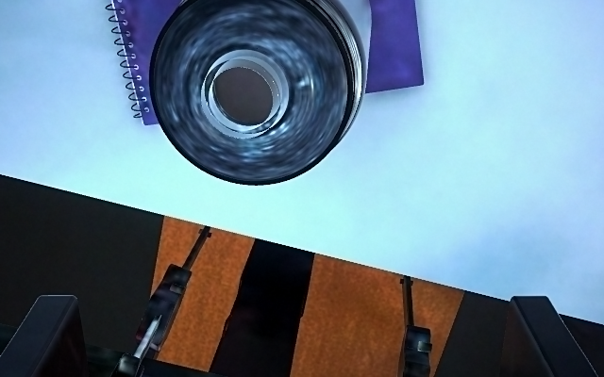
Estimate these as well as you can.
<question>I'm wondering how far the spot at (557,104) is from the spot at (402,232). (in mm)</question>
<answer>144</answer>
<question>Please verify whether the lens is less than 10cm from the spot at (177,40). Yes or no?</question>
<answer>No.</answer>
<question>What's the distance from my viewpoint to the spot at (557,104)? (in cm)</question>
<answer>46.8</answer>
